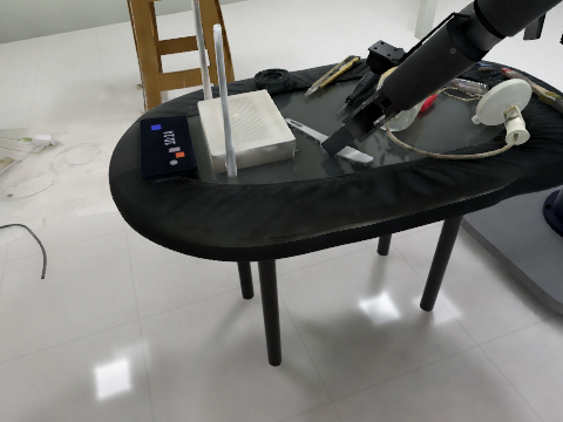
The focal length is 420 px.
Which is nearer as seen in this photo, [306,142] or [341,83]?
[306,142]

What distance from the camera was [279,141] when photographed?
1.672ft

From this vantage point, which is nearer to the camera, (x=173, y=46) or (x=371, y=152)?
(x=371, y=152)

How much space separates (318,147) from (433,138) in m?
0.148

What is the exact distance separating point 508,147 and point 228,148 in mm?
322

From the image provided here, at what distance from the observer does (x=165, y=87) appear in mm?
1466

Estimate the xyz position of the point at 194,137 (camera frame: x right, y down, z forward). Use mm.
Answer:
(-124, -103, 587)

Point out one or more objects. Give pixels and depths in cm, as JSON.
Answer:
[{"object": "yellow utility knife", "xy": [341, 68], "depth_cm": 70.9}, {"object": "white router", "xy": [251, 114], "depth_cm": 56.5}, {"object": "brown stool", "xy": [148, 62], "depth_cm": 141.0}, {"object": "white spatula", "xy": [357, 156], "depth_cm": 52.9}, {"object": "black phone", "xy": [168, 150], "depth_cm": 53.5}]

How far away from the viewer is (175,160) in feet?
1.698

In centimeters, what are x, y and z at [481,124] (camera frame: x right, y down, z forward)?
(26.5, -11.5, 57.9)

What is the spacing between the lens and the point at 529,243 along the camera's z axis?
2.977 ft

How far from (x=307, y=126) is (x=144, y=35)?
1015 millimetres

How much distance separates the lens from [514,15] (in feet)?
1.130

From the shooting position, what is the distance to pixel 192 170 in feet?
1.656

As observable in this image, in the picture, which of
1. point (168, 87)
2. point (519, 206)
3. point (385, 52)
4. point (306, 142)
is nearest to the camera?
point (385, 52)

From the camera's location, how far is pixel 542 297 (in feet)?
2.701

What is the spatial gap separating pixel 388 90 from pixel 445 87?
29.8 centimetres

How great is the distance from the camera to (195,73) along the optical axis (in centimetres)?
146.2
